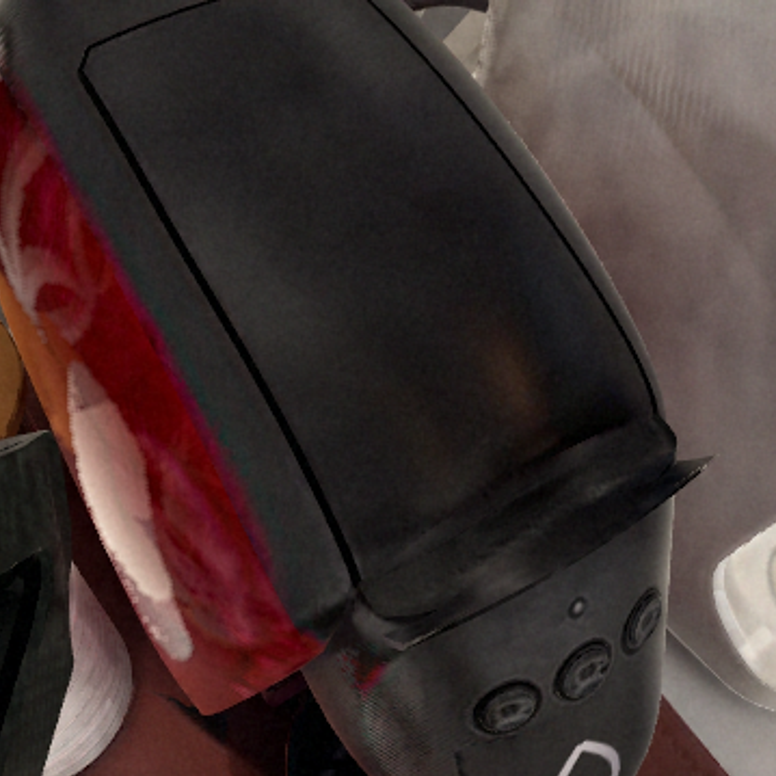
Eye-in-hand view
Input: How far is the surface at (154, 130) displaced sideways from the gripper fingers?
Output: 44 millimeters left
Input: Side offset from my fingertips to the surface at (688, 375)?
Output: 112 millimeters right
Input: Depth to the surface at (688, 375), please.
Output: ~295 millimeters
Input: Determine the axial distance between the fingertips and the surface at (154, 130).
Output: ~104 millimeters
